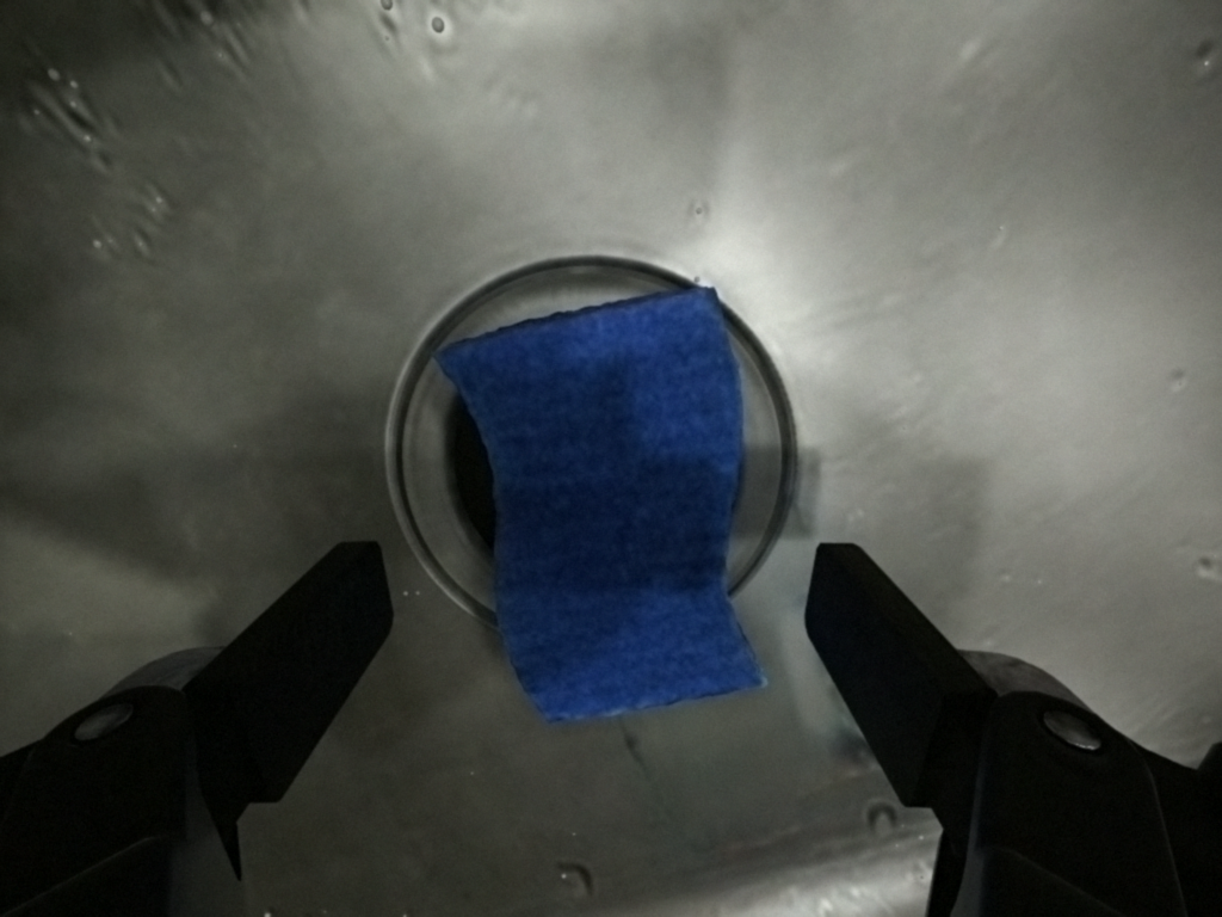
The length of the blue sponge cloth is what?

Roughly 111 mm.

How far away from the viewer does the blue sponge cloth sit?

Roughly 113 mm.

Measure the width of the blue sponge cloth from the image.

Roughly 63 mm.

